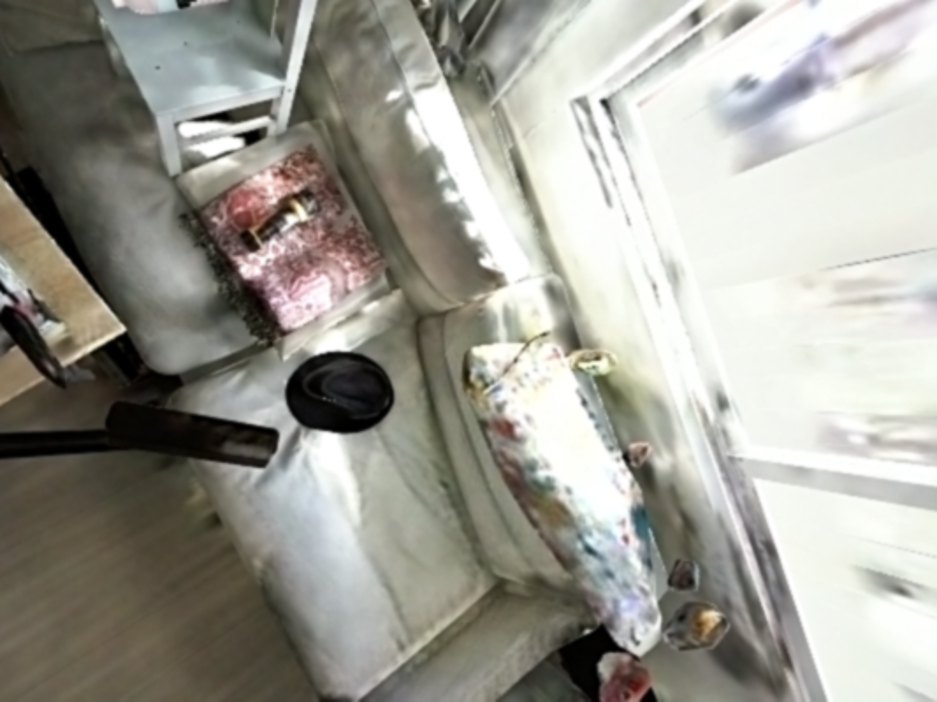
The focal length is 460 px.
What is the width of the black hat at <333, 384>, in cm? Number only. 28.7
Which is the closer of the two, the white chair at <224, 65> or the black hat at <333, 384>? white chair
Looking at the red patterned fringed cloth at <313, 259>, how wide is it, in cm? Number only. 37.5
Tell me the distance from the viewpoint to the beige cushion at <239, 164>. Report lengths in cm. Number only. 109.6
how far is the black hat at <333, 384> from the red patterned fringed cloth at <313, 259> in real life
Report lengths in cm. Number only. 30.1
